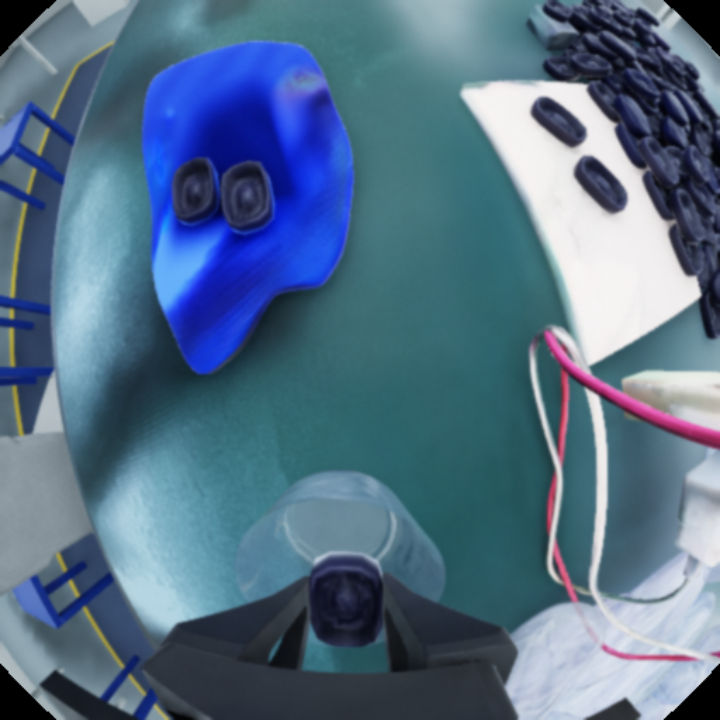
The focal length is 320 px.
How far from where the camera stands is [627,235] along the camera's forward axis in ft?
0.584

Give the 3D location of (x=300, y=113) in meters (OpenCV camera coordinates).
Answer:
(-0.043, -0.177, 0.183)

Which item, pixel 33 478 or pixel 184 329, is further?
pixel 33 478

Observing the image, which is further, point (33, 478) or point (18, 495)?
point (33, 478)

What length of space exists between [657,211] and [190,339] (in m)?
0.381

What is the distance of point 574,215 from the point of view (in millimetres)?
178

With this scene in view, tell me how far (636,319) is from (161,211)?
355 mm

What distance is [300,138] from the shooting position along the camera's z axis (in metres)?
0.185

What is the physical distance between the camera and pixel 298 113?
7.21 inches

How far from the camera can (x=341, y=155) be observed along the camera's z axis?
0.595 ft

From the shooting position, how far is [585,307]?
17.7 centimetres

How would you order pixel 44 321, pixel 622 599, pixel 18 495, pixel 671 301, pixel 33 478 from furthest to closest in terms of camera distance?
1. pixel 44 321
2. pixel 33 478
3. pixel 18 495
4. pixel 671 301
5. pixel 622 599

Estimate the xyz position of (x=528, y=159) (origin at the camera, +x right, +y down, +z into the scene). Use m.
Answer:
(0.120, -0.143, 0.179)

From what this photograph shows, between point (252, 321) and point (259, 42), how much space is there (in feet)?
0.920

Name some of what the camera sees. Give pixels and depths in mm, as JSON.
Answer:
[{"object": "blue cloth", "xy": [211, 110], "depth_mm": 187}, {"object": "red cable", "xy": [646, 412], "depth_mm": 69}, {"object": "white cable", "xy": [598, 540], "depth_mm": 93}]

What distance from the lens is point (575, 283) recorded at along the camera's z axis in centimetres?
17.7

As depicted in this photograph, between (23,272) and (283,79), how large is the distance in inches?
72.20

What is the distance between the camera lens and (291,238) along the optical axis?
0.179 meters
